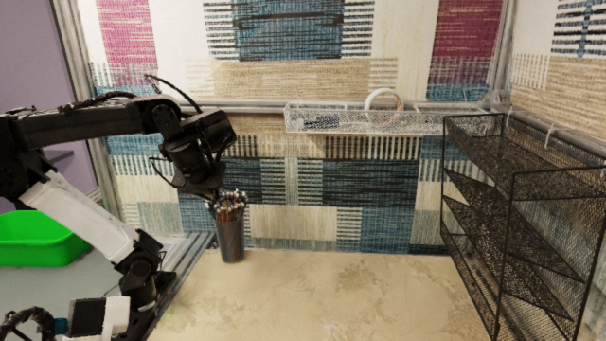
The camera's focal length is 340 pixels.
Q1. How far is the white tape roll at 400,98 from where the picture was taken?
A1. 29.9 inches

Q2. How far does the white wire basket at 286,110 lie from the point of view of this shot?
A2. 29.6 inches

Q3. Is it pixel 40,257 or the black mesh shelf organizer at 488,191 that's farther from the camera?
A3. pixel 40,257

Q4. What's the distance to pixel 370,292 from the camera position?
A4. 29.6 inches

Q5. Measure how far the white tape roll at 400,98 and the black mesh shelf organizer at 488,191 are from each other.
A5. 10.8 inches

